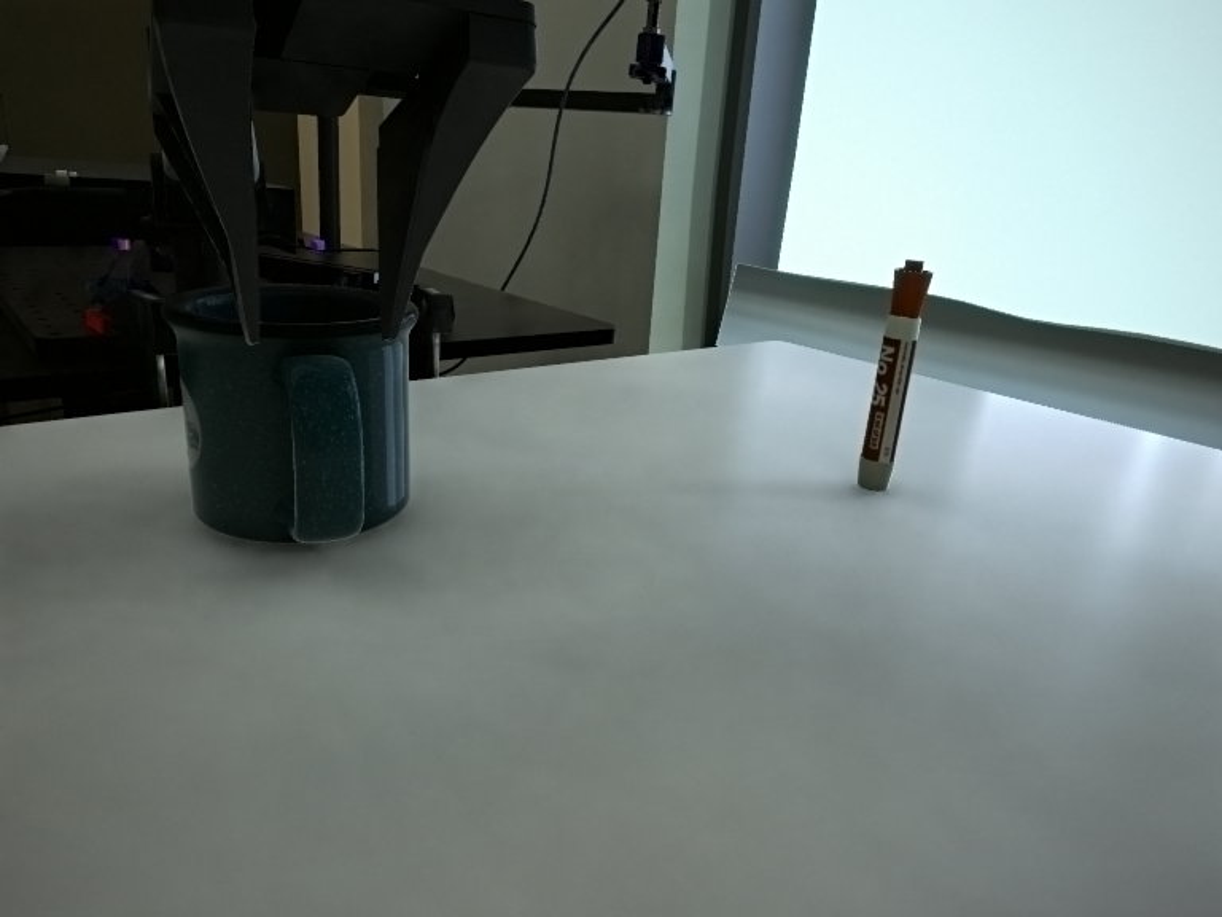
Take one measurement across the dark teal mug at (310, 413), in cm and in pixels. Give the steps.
Actual span ≈ 9.2 cm
Opposite edges: (183, 413), (408, 413)
Span in pixels = 408 - 183 = 225 px
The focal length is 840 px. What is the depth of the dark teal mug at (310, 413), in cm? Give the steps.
Depth = focal length · actual span / span in pixels = 840 · 9.2 / 225 = 34.3 cm
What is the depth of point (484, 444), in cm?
50.1
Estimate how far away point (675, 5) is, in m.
1.08
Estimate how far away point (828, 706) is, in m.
0.28
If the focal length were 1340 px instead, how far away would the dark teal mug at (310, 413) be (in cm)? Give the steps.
Depth = focal length · actual span / span in pixels = 1340 · 9.2 / 225 = 54.8 cm
